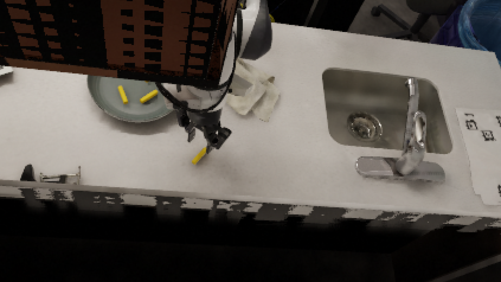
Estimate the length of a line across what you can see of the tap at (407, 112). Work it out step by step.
Real size ≈ 25.3 cm
Opposite edges: (404, 174), (410, 77)
Size in pixels = sqrt((410 - 404)^2 + (174 - 77)^2) = 97 px
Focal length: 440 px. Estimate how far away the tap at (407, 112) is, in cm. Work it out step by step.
Depth = focal length * real size / size in pixels = 440 * 25.3 / 97 = 114.8 cm
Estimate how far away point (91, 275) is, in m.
1.71
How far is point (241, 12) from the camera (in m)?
0.87
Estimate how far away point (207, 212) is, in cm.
104.3
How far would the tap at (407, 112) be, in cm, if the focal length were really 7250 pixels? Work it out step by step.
Depth = focal length * real size / size in pixels = 7250 * 25.3 / 97 = 1891.0 cm
